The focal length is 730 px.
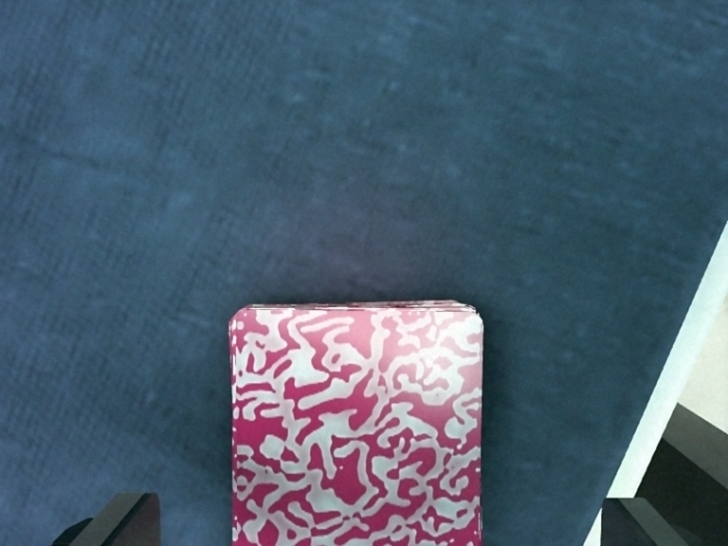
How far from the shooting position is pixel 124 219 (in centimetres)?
18.8

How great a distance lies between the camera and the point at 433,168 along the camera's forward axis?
0.186 m

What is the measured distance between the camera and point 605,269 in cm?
18.7

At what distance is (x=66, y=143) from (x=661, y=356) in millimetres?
163

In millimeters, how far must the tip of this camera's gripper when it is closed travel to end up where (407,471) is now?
25

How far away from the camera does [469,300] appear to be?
7.42 inches

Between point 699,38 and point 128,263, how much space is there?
6.11 inches

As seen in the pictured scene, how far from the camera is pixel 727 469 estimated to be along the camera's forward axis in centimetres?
42.9

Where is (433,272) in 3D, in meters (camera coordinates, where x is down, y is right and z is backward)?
(0.000, 0.018, -0.188)

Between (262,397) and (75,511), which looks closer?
(262,397)

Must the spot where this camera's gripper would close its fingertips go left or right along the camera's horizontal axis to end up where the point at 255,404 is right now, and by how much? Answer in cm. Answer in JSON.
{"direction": "left", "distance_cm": 2.8}

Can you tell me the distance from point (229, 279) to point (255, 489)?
53 mm

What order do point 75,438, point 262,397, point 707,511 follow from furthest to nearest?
point 707,511 → point 75,438 → point 262,397

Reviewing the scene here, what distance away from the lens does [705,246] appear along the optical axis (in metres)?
0.187

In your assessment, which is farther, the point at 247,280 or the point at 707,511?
the point at 707,511

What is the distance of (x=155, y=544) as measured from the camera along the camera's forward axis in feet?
0.459

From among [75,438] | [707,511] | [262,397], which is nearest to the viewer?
[262,397]

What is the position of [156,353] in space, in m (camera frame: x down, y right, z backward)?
(0.021, -0.054, -0.191)

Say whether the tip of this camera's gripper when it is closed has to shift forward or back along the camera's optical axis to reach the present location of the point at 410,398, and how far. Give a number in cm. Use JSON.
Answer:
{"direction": "forward", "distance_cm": 2.2}

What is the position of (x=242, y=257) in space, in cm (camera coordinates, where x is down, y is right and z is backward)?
(-0.4, -3.1, -18.9)

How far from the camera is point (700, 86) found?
183 millimetres

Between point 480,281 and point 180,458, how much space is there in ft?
0.301

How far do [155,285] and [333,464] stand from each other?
6.5 cm

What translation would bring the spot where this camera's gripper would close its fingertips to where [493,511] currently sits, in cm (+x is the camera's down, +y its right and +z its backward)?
(1.1, 3.1, -4.5)

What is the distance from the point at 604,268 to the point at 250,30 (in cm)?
10.8

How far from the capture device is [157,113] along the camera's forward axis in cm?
18.6
